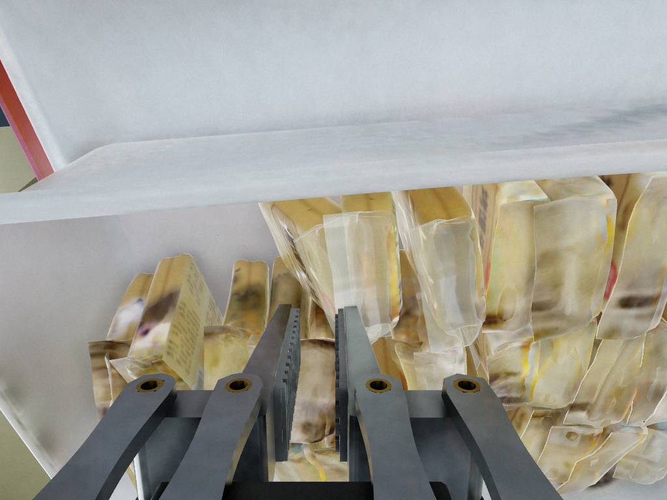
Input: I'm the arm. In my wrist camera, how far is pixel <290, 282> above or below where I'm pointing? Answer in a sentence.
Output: Seen from the wrist camera, pixel <290, 282> sits off the gripper axis vertically, at 0.2 centimetres up.
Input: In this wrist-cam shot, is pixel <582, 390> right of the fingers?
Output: Yes.
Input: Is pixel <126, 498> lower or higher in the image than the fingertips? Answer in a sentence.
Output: Pixel <126, 498> is lower in the image.
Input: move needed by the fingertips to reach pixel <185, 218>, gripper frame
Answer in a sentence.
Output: The arm brings its fingertips to pixel <185, 218> by translating the gripper 6.6 centimetres left, 3.0 centimetres up and 7.1 centimetres forward.
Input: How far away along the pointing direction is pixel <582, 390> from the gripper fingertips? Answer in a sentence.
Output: Ignoring sideways offset, pixel <582, 390> is ahead of the fingertips along the gripper's pointing direction by 2.3 centimetres.
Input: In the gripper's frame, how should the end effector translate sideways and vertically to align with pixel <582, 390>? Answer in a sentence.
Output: To line the gripper up with pixel <582, 390> in its own frame, it should move 11.1 centimetres right and 3.5 centimetres down.
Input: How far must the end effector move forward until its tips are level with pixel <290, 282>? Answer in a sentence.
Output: Moving straight along its axis, the tool tip reaches the level of pixel <290, 282> after 5.5 centimetres.
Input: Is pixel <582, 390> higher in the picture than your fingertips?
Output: No.
